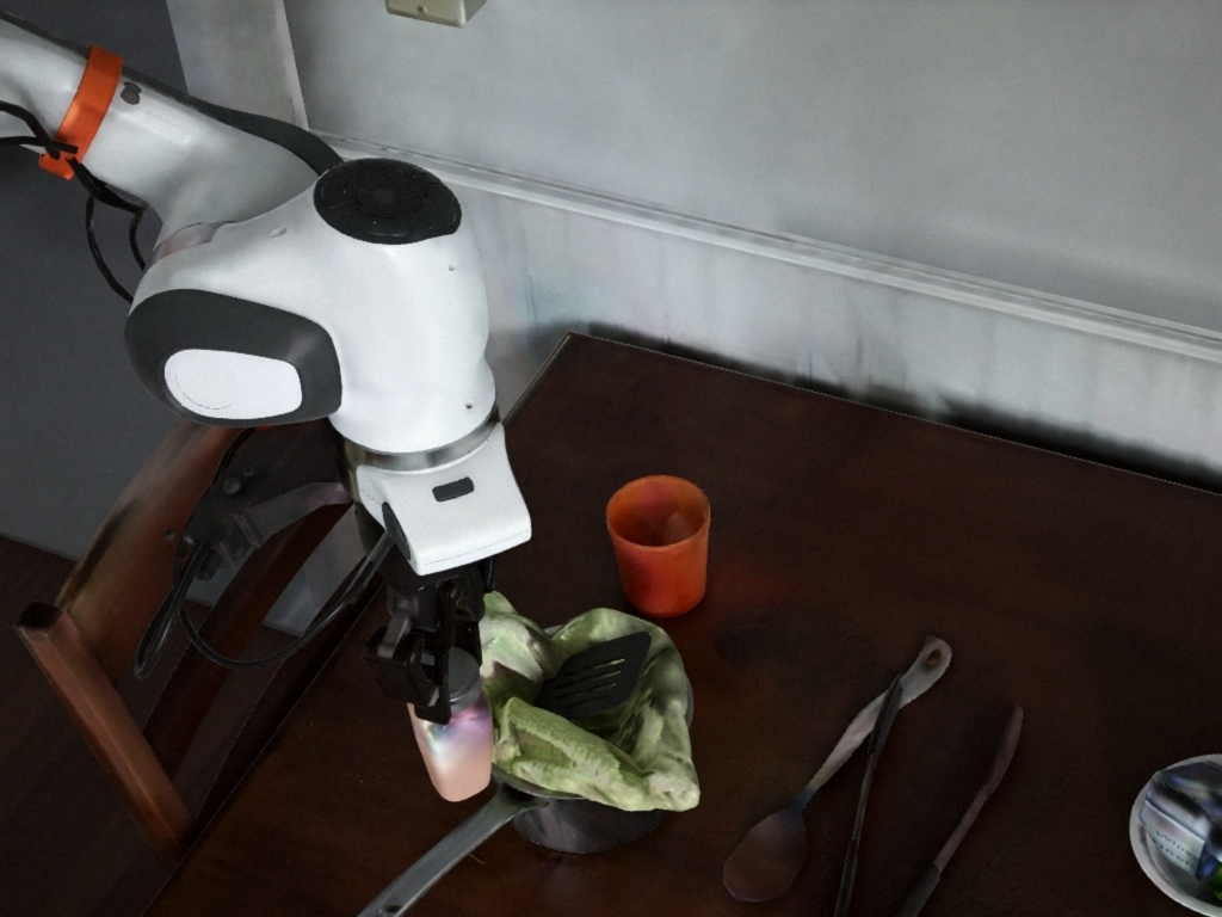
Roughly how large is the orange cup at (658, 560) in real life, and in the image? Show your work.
Actual size ≈ 10.6 cm
Edge pixels: (658, 475), (658, 617)
Size in pixels = 617 - 475 = 142 px
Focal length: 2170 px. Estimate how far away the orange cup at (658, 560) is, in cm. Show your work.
Distance from the camera = focal length · actual size / size in pixels = 2170 · 10.6 / 142 = 162.0 cm
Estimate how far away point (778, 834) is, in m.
1.470
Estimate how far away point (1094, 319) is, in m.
1.653
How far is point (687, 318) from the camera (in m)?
1.854
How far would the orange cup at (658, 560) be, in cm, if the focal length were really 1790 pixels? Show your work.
Distance from the camera = focal length · actual size / size in pixels = 1790 · 10.6 / 142 = 133.6 cm
